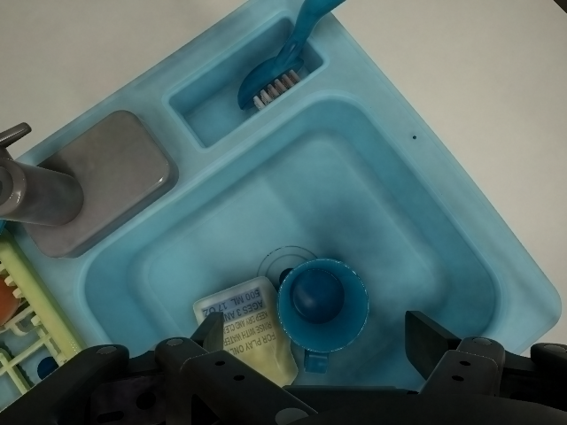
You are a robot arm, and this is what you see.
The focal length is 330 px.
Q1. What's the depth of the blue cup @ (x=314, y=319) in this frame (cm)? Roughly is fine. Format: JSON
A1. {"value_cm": 24}

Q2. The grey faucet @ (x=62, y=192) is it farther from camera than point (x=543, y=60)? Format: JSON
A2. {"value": false}

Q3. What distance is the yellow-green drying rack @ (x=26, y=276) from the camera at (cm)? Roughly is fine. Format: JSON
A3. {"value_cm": 18}

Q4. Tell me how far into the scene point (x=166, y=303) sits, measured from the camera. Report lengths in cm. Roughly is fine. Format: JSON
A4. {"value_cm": 25}

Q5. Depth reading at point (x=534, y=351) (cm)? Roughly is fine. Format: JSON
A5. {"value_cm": 10}

